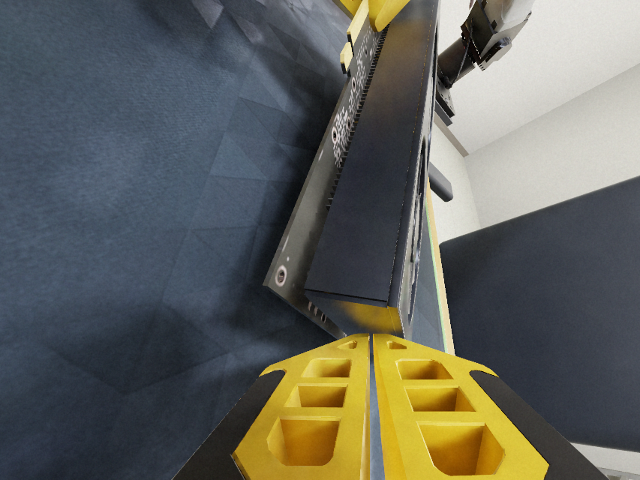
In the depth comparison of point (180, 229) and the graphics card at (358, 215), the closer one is the graphics card at (358, 215).
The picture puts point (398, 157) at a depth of 8.4 cm.
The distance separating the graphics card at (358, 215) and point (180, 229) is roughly 7.6 cm.
